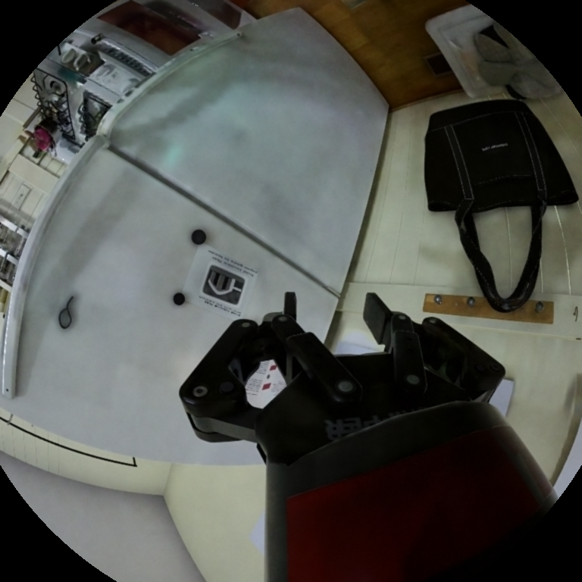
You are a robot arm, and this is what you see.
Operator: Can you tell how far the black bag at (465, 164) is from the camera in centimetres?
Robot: I'd say 44.8cm.
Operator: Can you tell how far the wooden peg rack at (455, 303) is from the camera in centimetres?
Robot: I'd say 43.0cm.
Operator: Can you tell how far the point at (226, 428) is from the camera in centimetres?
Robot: I'd say 6.9cm.
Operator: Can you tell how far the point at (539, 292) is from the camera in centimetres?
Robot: I'd say 28.8cm.
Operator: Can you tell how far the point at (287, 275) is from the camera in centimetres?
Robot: I'd say 53.4cm.
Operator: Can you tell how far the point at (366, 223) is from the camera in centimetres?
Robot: I'd say 78.0cm.
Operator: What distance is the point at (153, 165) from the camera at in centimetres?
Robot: Depth: 32.7cm.
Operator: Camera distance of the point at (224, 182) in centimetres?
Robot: About 42.0cm from the camera.
